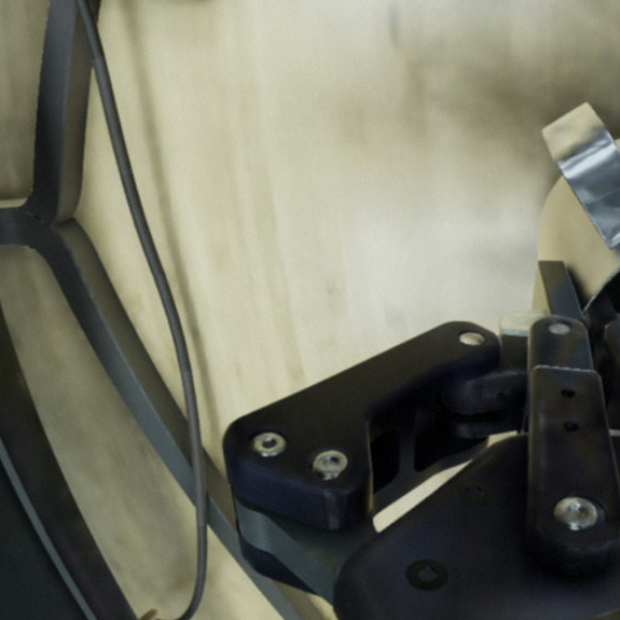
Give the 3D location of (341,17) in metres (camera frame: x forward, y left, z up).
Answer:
(0.204, -0.008, 0.103)

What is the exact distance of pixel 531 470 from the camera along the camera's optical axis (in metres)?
0.078

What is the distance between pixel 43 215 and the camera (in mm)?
264

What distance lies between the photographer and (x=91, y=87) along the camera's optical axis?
24.8 centimetres

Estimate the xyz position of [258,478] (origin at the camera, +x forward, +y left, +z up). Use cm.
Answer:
(8.7, 0.8, -2.4)

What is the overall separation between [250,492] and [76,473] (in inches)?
12.41

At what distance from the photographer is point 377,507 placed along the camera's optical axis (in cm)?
11.1

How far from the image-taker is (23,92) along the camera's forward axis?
260 millimetres

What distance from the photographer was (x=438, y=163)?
217mm

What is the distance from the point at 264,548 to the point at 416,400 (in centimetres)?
3.6

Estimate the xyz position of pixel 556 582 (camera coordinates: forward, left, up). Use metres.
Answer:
(0.067, -0.028, -0.034)

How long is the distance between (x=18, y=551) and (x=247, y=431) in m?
0.199

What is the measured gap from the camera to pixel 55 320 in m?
0.311

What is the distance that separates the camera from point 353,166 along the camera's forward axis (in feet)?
0.745

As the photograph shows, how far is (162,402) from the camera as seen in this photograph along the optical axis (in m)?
0.297
